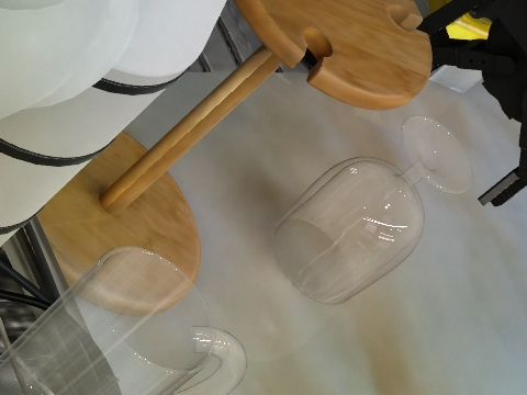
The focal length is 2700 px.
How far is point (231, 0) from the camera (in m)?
2.043
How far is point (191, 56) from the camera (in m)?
1.218
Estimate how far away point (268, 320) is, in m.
1.847
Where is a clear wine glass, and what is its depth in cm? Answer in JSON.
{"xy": [345, 259], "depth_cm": 186.1}
